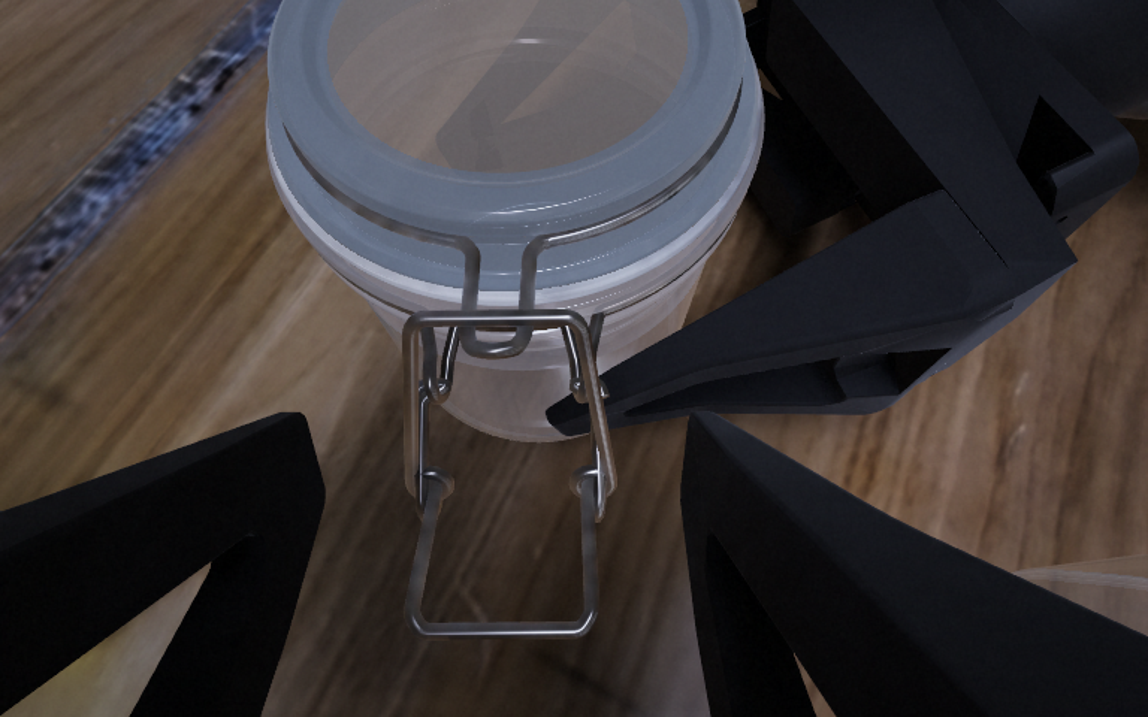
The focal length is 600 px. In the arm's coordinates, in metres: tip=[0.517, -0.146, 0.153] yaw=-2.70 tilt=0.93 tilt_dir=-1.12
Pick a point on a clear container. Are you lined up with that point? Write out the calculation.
Clear container: at (437, 162)
Spot straight below the gripper: (537, 530)
Error right in the picture ≈ -0.008 m
Error up in the picture ≈ 0.035 m
Picture right, in the arm's axes = (cos(yaw), sin(yaw)) = (cos(-2.70), sin(-2.70)) = (-0.904, -0.427)
Picture up, in the arm's axes = (-sin(yaw), cos(yaw)) = (0.427, -0.904)
Move = error right × picture right + error up × picture up = -0.008 × (-0.904, -0.427) + 0.035 × (0.427, -0.904) = (0.022, -0.028) m
Goal = tip + move = (0.517, -0.146) + (0.022, -0.028) = (0.539, -0.174) m
Distance to move = √(0.022² + (-0.028)²) = 0.036 m
Lined up (within 0.02 m)? 0.036 ≥ 0.02, so no
